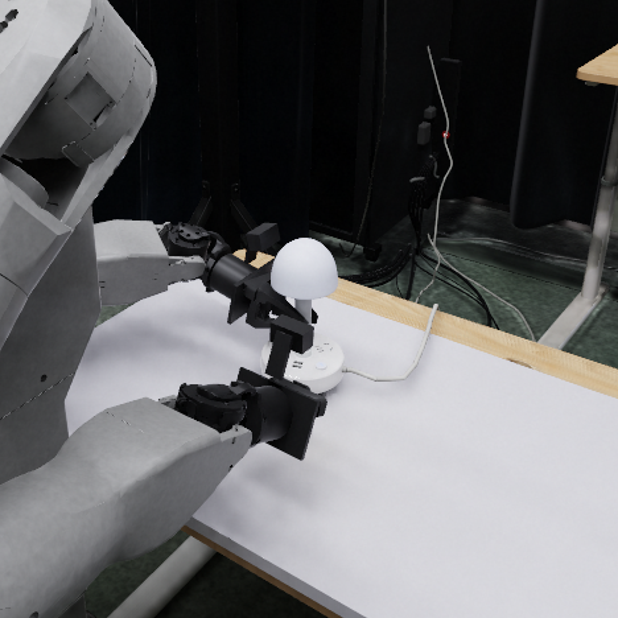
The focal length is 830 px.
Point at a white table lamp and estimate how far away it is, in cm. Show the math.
Pixel: (313, 264)
Edge pixels: (281, 249), (327, 295)
Size in the image = sqrt((327 - 281)**2 + (295 - 249)**2) = 65 px
Actual size ~ 8.3 cm
Depth = focal length * actual size / size in the image = 830 * 8.3 / 65 = 106.0 cm
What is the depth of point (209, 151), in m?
2.364
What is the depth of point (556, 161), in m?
2.789
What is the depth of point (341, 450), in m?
1.019
